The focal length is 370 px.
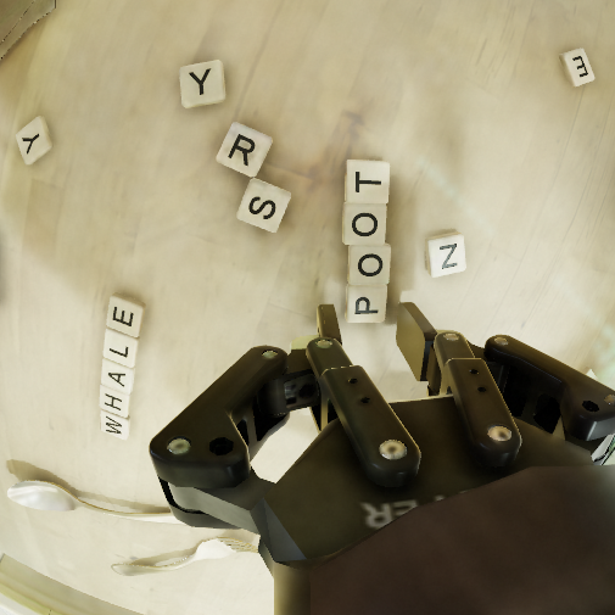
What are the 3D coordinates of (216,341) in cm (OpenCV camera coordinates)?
(-4.6, 1.7, 18.2)

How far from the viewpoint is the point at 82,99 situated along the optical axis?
13.2cm

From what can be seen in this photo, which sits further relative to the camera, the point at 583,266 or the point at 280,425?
the point at 583,266

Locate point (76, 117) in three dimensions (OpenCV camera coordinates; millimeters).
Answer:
(-112, -90, 135)

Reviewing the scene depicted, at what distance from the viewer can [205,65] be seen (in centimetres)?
12.7

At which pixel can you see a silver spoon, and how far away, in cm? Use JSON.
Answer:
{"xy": [66, 501], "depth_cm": 23.2}

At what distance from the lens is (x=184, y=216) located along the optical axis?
6.20 inches

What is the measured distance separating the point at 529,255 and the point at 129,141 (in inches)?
8.19

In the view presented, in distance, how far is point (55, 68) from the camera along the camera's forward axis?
0.406 ft

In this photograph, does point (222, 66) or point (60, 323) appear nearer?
point (222, 66)

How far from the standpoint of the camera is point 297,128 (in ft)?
0.47

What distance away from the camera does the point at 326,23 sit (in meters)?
0.13

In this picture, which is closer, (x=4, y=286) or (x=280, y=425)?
(x=280, y=425)

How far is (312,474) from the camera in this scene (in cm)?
7.4

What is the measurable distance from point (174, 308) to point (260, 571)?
0.860 feet

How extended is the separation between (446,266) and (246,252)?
0.309 ft

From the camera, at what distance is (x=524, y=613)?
23 millimetres

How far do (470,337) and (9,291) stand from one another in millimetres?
267
